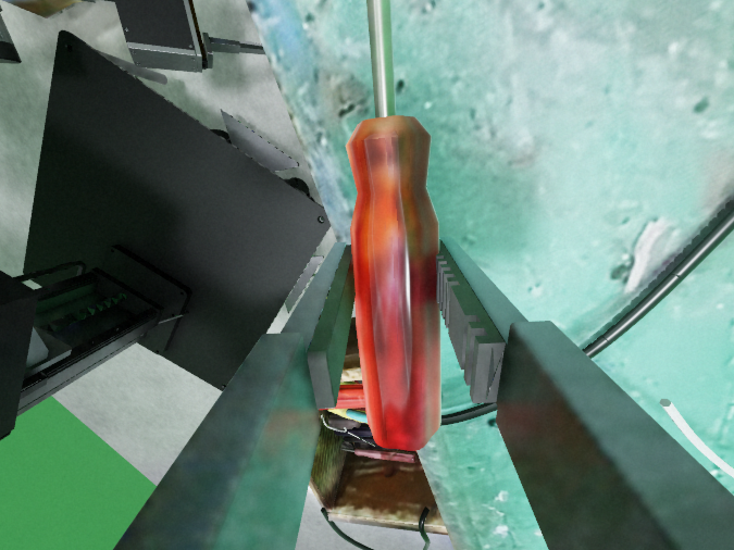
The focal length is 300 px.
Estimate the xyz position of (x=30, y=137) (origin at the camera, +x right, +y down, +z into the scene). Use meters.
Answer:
(-0.976, -0.398, 0.929)

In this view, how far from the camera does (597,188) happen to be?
0.116 m

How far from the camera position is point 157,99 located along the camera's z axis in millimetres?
499

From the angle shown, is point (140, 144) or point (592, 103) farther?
point (140, 144)

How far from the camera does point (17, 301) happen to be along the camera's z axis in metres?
0.216

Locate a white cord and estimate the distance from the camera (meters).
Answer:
(691,434), 0.097 meters

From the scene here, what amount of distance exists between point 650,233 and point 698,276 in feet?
0.099

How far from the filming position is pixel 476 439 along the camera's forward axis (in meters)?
0.168

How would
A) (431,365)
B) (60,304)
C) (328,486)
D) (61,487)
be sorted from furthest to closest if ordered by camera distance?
(61,487), (60,304), (328,486), (431,365)

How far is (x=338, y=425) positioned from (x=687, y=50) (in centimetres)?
44.1

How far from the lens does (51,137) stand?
0.551m

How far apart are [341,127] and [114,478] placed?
1.904 m

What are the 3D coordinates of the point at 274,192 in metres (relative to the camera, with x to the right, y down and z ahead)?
(-0.155, -0.138, 0.518)

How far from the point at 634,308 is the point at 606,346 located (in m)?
0.021

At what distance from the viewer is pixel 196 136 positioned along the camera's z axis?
50.8 cm

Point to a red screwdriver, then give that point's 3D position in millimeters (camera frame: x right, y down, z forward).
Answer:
(406, 272), at (10, 0, 72)

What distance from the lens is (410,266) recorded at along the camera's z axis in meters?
0.072

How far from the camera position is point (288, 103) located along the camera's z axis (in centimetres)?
12.5

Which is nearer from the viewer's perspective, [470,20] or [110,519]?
[470,20]
